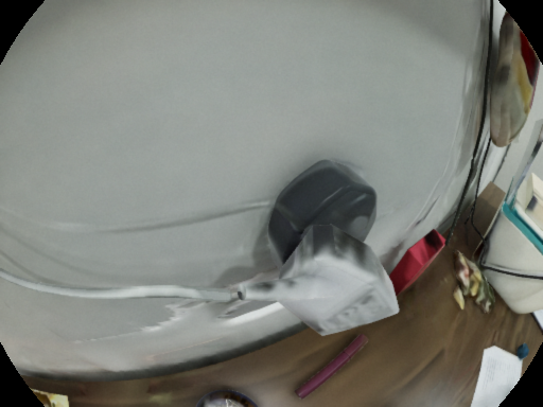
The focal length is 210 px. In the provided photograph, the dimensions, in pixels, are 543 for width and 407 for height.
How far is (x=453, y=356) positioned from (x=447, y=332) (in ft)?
0.15

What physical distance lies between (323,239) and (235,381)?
0.820 feet

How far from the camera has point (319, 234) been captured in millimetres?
74

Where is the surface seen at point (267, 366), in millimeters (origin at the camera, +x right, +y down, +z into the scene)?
(-5, 207, 211)

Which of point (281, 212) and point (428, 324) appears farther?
point (428, 324)

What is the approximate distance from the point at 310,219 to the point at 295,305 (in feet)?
0.12

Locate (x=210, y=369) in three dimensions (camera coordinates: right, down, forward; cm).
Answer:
(-7.9, 21.4, 20.3)

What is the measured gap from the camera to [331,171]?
94 millimetres

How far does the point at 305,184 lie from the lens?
97mm

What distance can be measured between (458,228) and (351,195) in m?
0.54

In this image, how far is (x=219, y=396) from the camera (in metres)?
0.16

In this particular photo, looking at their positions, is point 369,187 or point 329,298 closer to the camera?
point 329,298

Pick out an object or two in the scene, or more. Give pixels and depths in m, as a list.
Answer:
- white cable (198, 292): 0.048 m
- purple marker (309, 389): 0.173 m
- white power adapter (328, 281): 0.065 m
- small red box (400, 275): 0.242 m

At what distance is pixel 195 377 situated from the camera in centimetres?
19.1

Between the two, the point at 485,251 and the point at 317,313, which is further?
the point at 485,251

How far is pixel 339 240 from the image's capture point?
0.07 m

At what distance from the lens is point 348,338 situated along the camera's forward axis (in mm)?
235

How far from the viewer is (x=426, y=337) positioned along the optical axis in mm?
212
